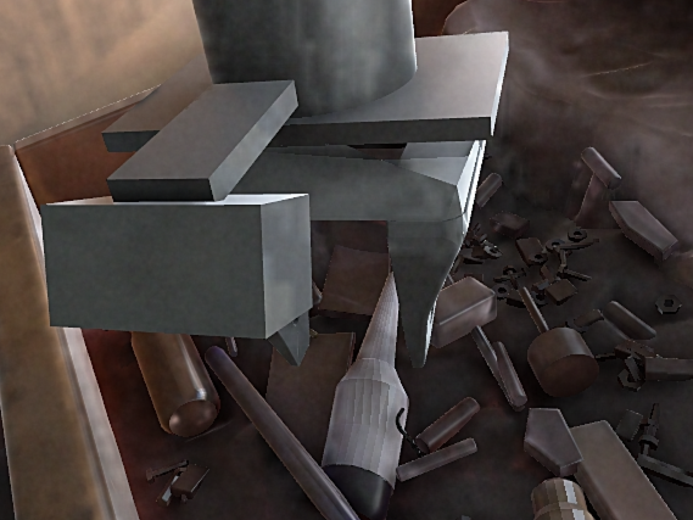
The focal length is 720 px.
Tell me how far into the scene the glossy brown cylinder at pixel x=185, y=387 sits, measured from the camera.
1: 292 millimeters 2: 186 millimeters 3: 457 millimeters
1
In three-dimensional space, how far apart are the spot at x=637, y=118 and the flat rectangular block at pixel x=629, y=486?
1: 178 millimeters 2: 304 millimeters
1
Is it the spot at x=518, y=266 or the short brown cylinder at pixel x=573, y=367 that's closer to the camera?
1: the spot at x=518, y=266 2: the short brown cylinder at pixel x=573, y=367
2
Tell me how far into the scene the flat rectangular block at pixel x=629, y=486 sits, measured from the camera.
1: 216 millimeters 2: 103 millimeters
1
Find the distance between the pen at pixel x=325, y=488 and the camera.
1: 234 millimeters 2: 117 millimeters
1
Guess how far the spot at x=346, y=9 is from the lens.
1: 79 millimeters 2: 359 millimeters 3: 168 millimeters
3
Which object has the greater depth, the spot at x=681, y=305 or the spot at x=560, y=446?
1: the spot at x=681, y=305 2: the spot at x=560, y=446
1
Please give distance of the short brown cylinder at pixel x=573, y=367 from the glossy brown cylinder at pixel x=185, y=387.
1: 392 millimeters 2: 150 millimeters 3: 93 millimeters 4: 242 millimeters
2
